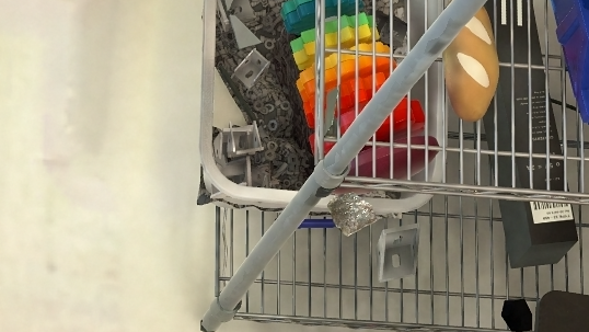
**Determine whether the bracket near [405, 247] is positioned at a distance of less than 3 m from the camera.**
nope

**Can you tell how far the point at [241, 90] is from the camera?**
Along the camera's viewing axis, the point at [241, 90] is 4.42 m out.

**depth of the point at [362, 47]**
Looking through the camera, the point at [362, 47] is about 4.25 m away.

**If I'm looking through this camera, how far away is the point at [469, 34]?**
The point at [469, 34] appears at a camera distance of 3.86 m.

